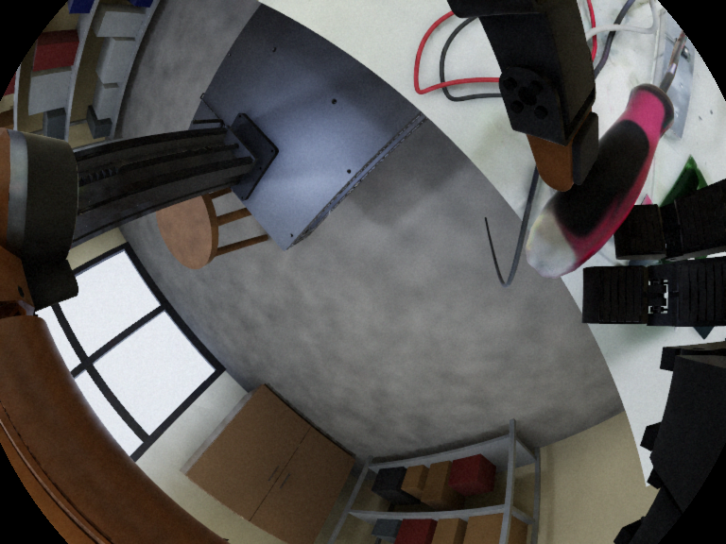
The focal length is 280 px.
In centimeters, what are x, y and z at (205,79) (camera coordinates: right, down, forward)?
(-80.0, -97.8, 100.5)

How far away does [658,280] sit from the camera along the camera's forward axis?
6.6cm

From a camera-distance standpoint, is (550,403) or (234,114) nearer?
(234,114)

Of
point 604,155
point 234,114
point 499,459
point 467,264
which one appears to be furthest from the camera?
point 499,459

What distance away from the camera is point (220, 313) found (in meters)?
1.720

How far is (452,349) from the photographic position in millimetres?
1171

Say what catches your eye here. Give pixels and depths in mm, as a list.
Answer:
- stool [198,249]: 799 mm
- screwdriver [626,155]: 66 mm

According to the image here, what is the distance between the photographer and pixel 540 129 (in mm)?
64

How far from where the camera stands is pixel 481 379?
46.59 inches

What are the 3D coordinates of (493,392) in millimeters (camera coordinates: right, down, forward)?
(658, 606, 1192)

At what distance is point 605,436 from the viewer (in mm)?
927

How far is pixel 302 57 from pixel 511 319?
1136 millimetres

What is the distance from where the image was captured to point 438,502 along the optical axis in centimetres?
119.5

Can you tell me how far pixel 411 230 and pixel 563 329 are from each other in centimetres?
77.2

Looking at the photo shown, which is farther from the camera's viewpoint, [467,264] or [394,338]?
[394,338]

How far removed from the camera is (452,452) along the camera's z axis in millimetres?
1359

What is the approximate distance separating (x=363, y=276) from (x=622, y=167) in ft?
3.640

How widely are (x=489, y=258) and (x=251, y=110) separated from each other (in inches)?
35.67
